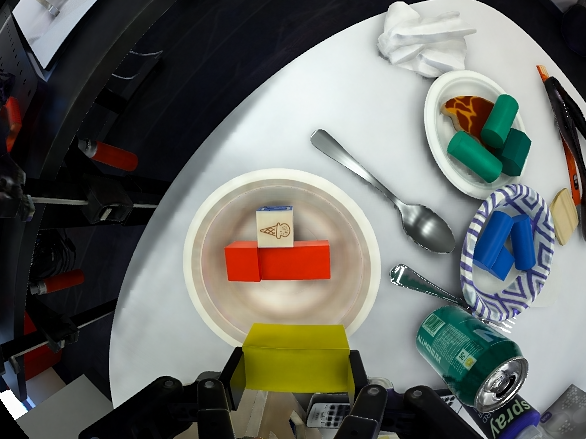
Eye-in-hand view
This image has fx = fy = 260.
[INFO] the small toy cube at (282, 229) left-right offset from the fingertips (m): left by 0.015
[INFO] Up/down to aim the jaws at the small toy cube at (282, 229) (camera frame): up
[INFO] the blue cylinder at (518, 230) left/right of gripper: right
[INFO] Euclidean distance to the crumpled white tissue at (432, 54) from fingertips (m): 0.311
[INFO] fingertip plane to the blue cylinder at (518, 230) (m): 0.080
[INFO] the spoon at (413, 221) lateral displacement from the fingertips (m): right by 0.110
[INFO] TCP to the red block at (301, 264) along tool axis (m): 0.071
